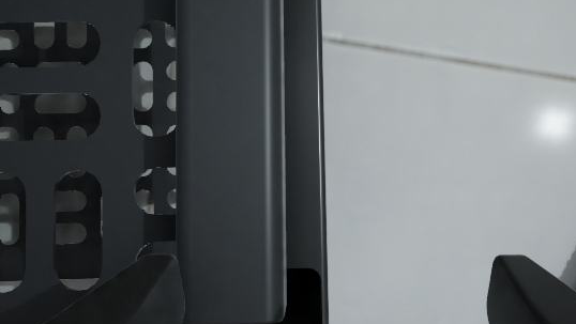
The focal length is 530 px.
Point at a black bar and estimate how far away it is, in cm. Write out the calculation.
Location: (229, 263)
Edges: (175, 144), (284, 143)
Span in pixels = sqrt((284 - 175)**2 + (144 - 143)**2) = 109 px
Real span ~ 2.2 cm
Distance = focal length * real span / span in pixels = 530 * 2.2 / 109 = 10.7 cm
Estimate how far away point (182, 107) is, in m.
0.11
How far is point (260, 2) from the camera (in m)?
0.11
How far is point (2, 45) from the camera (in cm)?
35.3
